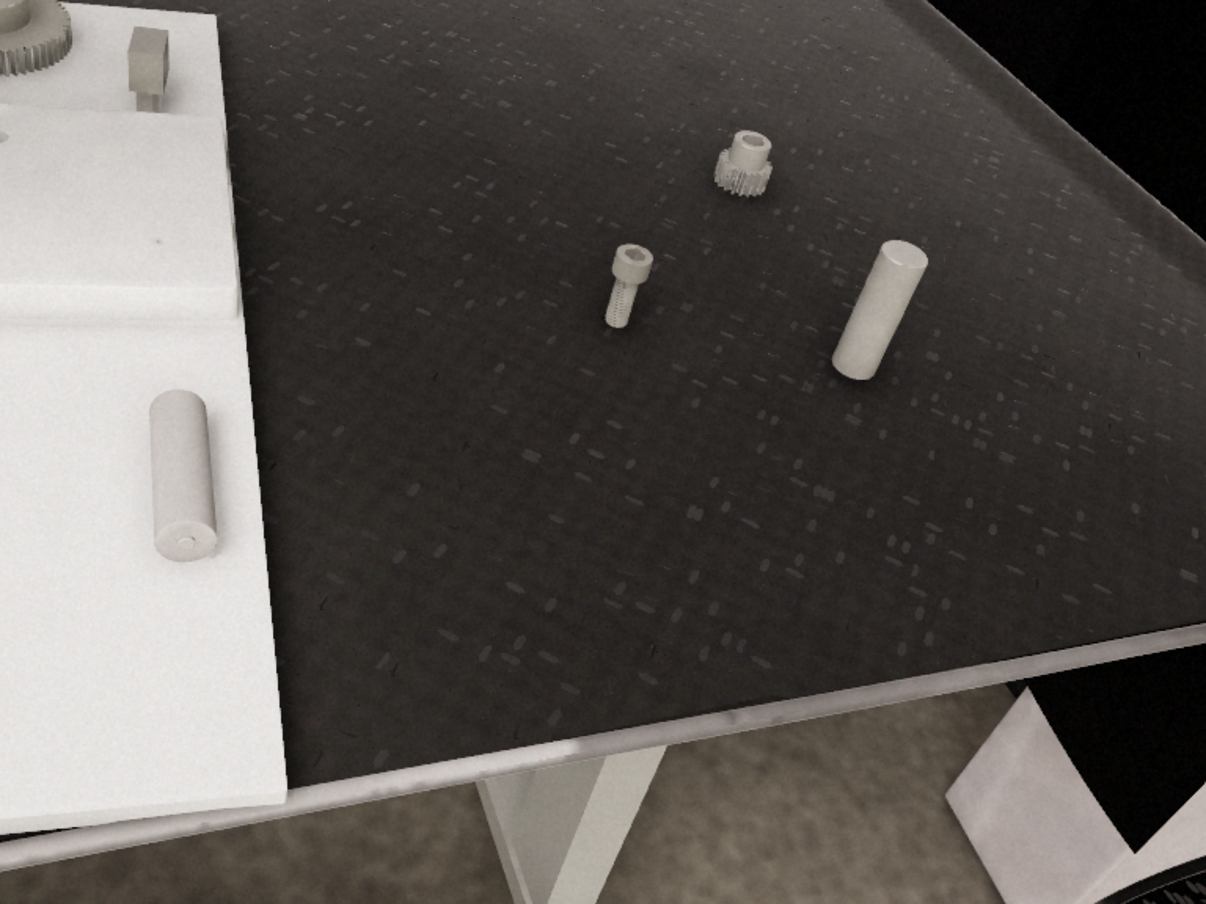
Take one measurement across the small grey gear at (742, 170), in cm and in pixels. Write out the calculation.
True size ≈ 2.6 cm
Opposite edges: (736, 192), (754, 132)
Size in pixels = √((754 - 736)² + (192 - 132)²) = 63 px
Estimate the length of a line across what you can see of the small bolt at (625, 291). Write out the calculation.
True size ≈ 3.0 cm
Opposite edges: (616, 327), (637, 245)
Size in pixels = √((637 - 616)² + (327 - 245)²) = 85 px
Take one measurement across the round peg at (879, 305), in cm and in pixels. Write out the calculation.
True size ≈ 5.1 cm
Opposite edges: (846, 376), (910, 243)
Size in pixels = √((910 - 846)² + (376 - 243)²) = 148 px
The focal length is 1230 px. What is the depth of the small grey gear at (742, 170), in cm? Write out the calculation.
Distance from the camera = focal length × true size / size in pixels = 1230 × 2.6 / 63 = 50.8 cm
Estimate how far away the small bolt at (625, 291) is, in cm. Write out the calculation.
Distance from the camera = focal length × true size / size in pixels = 1230 × 3.0 / 85 = 43.4 cm
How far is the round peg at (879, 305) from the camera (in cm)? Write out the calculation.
Distance from the camera = focal length × true size / size in pixels = 1230 × 5.1 / 148 = 42.4 cm
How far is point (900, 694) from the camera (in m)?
0.33
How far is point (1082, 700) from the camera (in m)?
0.68
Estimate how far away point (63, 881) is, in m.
1.05
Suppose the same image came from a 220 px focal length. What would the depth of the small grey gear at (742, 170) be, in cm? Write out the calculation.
Distance from the camera = focal length × true size / size in pixels = 220 × 2.6 / 63 = 9.1 cm
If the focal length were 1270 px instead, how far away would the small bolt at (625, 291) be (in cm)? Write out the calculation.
Distance from the camera = focal length × true size / size in pixels = 1270 × 3.0 / 85 = 44.8 cm
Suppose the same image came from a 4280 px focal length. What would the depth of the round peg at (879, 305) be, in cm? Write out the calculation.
Distance from the camera = focal length × true size / size in pixels = 4280 × 5.1 / 148 = 147.5 cm
